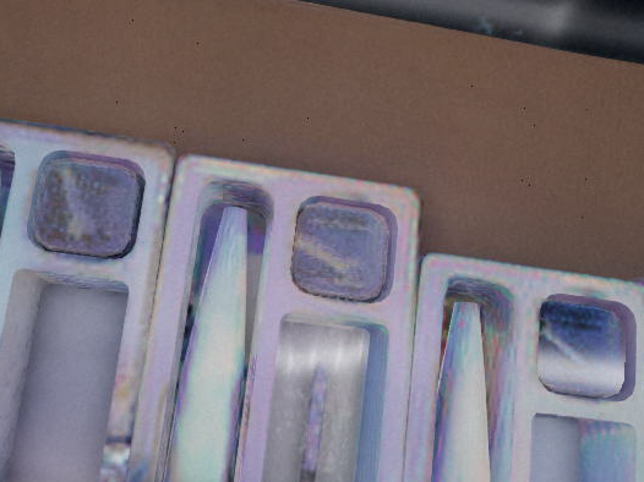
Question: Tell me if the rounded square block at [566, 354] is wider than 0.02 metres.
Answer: Yep

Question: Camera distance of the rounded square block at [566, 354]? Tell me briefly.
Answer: The distance between the lens and the rounded square block at [566, 354] is 20.6 centimetres.

